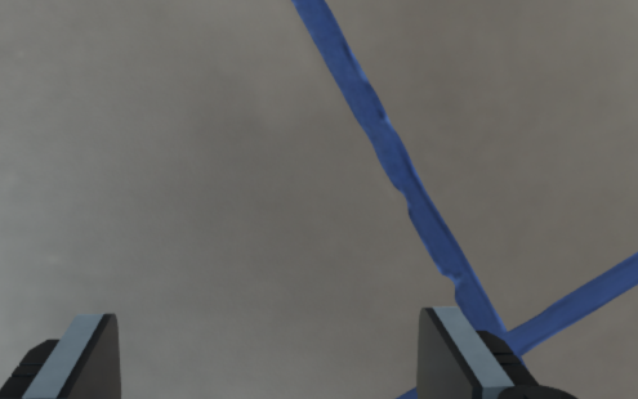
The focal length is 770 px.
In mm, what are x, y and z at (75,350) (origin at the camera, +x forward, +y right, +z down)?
(128, -41, 25)

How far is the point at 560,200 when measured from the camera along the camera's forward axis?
0.852ft

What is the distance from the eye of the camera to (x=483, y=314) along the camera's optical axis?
26.1cm

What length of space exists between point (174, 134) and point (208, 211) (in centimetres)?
2.7

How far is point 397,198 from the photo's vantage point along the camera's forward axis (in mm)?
253

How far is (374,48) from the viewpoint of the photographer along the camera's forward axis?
247 mm

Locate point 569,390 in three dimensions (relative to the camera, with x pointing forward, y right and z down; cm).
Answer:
(26.8, 8.6, 6.6)

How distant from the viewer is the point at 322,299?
0.834ft

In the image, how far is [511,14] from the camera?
25.1 centimetres

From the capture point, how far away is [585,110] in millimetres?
257

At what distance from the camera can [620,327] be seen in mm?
268

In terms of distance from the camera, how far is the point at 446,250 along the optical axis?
0.257 meters

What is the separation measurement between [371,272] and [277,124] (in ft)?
0.190

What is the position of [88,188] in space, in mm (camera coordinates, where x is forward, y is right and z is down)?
(241, -73, -3)
